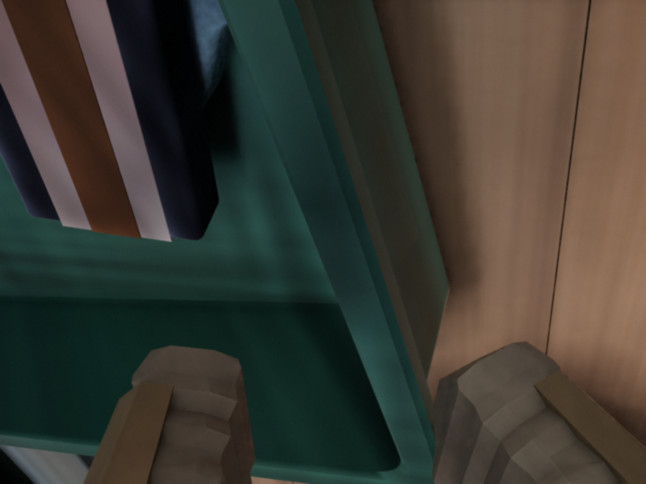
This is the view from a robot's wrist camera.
Give me the range from the camera to the spot at pixel column 151, row 449. ~8.9 centimeters.
Who is nearer to the camera, the spot at pixel column 94, row 80 or the spot at pixel column 244, row 475? The spot at pixel column 244, row 475.
hey which is further back, the spot at pixel column 136, row 115 or the spot at pixel column 279, row 470 The spot at pixel column 279, row 470.
